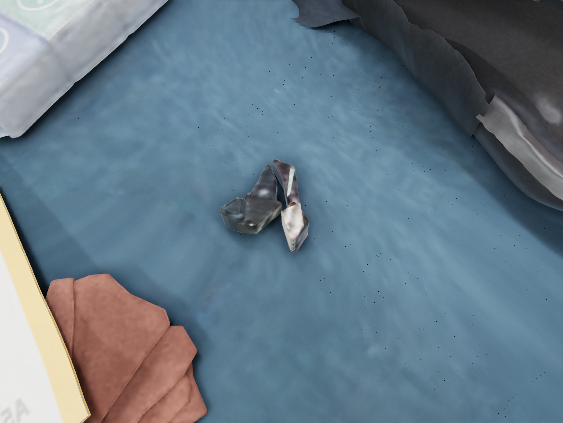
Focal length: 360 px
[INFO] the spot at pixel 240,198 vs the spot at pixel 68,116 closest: spot at pixel 240,198
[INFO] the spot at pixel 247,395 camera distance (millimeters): 178
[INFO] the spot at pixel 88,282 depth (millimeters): 188
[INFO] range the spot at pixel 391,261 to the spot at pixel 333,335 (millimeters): 53
